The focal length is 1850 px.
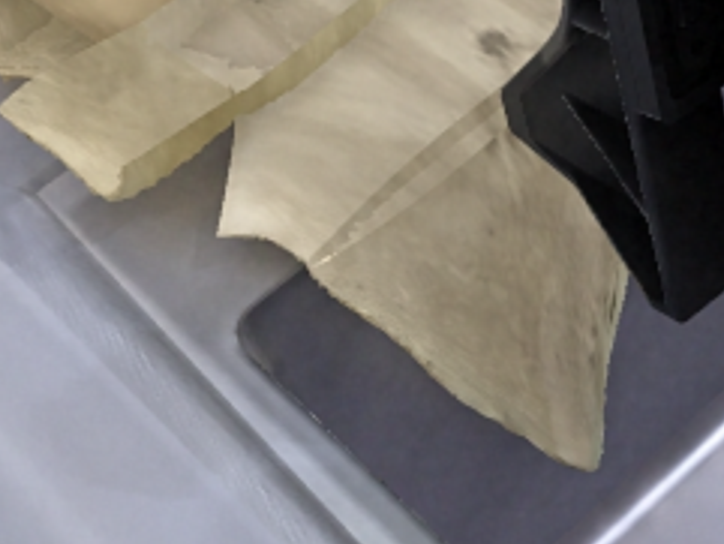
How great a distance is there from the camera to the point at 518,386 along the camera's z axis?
0.529 m

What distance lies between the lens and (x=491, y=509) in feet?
1.875

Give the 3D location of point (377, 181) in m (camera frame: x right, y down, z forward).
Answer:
(0.004, -0.022, 0.451)

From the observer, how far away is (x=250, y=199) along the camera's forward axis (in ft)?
1.468

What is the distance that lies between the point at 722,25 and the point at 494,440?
25.0cm

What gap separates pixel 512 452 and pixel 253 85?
161 mm

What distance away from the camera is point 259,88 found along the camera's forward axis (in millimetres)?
459

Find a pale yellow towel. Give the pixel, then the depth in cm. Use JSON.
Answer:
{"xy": [139, 16], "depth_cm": 48.2}

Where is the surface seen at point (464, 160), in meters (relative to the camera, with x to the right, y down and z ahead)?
(0.025, -0.027, 0.455)

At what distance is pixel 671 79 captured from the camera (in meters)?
0.318

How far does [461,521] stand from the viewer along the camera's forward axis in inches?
22.19

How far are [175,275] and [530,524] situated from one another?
187 mm

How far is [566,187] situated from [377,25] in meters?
0.065

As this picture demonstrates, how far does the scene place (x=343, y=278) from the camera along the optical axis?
0.447m

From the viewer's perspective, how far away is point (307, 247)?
441 millimetres
